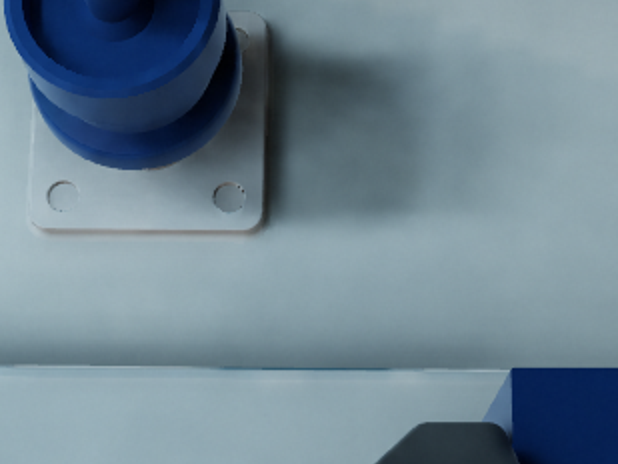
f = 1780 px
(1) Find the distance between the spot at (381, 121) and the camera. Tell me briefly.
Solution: The spot at (381, 121) is at a depth of 13.6 cm.
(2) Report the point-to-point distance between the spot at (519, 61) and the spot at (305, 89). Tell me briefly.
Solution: The distance separating the spot at (519, 61) and the spot at (305, 89) is roughly 1.7 cm.
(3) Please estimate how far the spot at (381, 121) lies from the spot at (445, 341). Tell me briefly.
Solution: Between the spot at (381, 121) and the spot at (445, 341), the distance is 1.8 cm.
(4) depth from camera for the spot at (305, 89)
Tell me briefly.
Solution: In this image, the depth of the spot at (305, 89) is roughly 13.6 cm.
